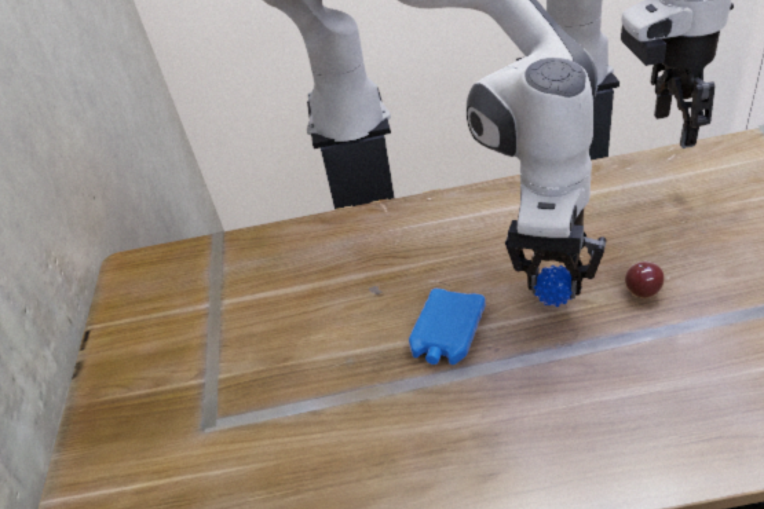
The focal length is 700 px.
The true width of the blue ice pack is 0.089m.
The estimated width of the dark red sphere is 0.054m.
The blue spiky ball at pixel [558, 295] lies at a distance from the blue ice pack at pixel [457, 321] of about 0.149m.
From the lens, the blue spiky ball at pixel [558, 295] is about 1.014m away.
